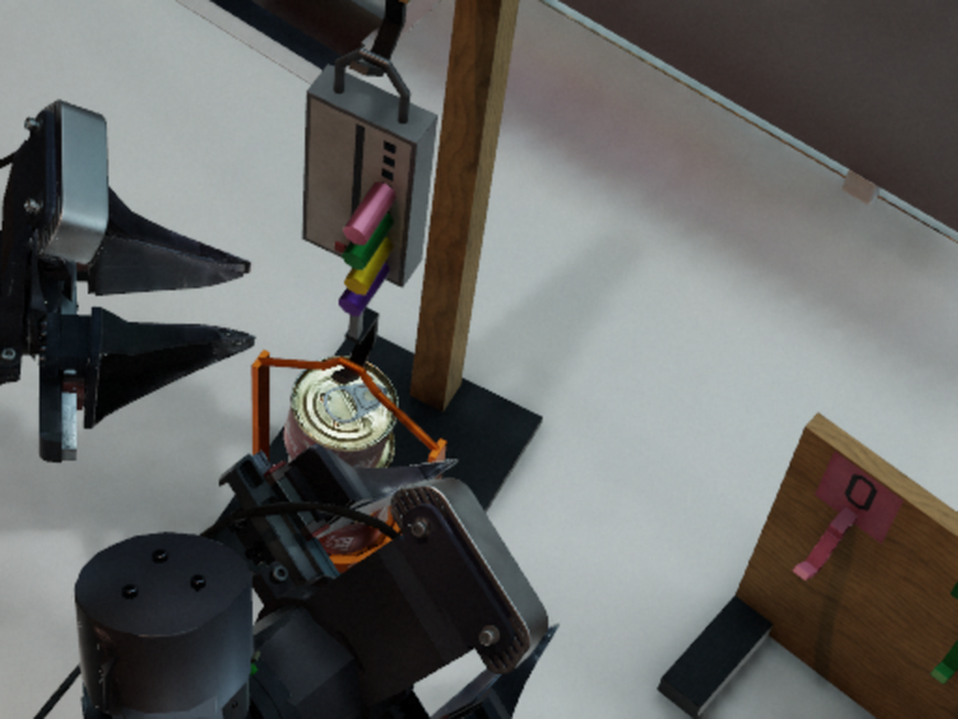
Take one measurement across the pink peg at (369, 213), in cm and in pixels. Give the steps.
True span: about 2.8 cm
Endpoints: (351, 241), (388, 185)
Apparent span = sqrt((388 - 351)^2 + (241 - 185)^2) = 67 px
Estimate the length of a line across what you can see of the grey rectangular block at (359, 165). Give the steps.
True span: about 5.5 cm
Endpoints: (305, 159), (431, 173)
Apparent span = sqrt((431 - 305)^2 + (173 - 159)^2) = 127 px
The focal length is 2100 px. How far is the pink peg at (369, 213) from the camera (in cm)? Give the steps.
Distance from the camera = focal length * true span / apparent span = 2100 * 2.8 / 67 = 87.8 cm
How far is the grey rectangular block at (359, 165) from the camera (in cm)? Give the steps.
Distance from the camera = focal length * true span / apparent span = 2100 * 5.5 / 127 = 90.9 cm
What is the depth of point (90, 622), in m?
0.718
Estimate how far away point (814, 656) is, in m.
1.129
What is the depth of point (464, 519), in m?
0.776
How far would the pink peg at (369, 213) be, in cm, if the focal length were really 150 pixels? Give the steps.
Distance from the camera = focal length * true span / apparent span = 150 * 2.8 / 67 = 6.3 cm
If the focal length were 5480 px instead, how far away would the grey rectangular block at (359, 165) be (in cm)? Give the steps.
Distance from the camera = focal length * true span / apparent span = 5480 * 5.5 / 127 = 237.3 cm
